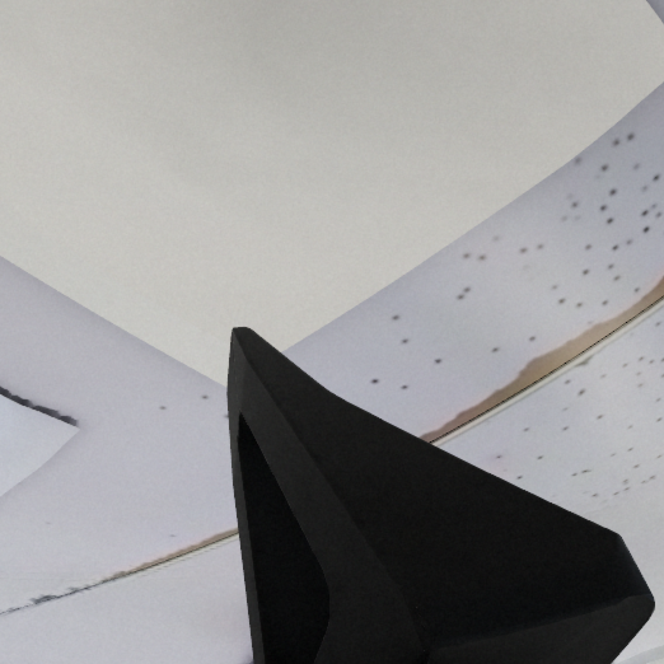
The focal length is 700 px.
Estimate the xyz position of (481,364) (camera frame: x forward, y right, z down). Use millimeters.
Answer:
(236, 50, 12)

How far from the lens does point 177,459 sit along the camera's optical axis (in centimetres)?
26.4

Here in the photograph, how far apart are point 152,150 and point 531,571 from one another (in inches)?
5.32

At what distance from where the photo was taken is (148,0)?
0.127 m

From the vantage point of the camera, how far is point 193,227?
0.174m

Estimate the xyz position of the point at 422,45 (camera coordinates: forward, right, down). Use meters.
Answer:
(0.143, 0.022, -0.060)

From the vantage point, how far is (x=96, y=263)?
0.180 meters

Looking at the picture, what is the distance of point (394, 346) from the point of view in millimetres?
223

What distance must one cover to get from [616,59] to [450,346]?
104 millimetres

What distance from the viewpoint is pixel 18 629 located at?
44.8cm

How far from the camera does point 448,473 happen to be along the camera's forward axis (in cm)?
6.3

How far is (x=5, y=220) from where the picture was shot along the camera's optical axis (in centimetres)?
16.5

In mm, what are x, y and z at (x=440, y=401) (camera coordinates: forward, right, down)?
(249, 39, 25)

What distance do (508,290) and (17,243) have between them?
0.466 feet

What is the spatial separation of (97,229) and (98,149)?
1.00 inches

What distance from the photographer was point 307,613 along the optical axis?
93mm
